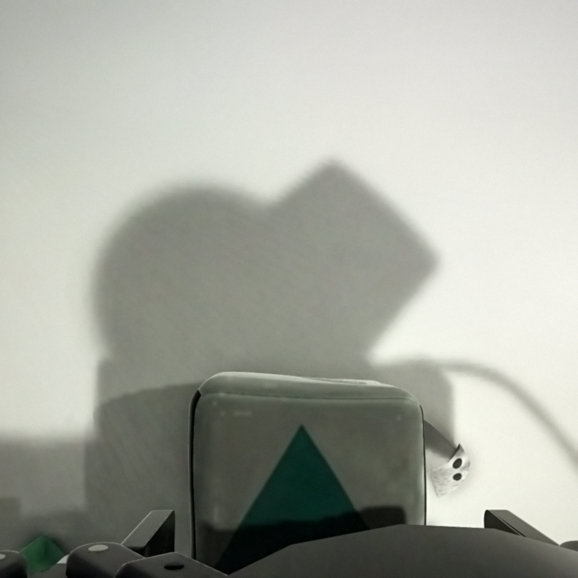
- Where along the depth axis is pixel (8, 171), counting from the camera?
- 29.0 cm
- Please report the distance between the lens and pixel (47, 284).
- 28.3 cm
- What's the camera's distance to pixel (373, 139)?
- 29.1 cm
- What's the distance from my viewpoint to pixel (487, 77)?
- 29.4 cm
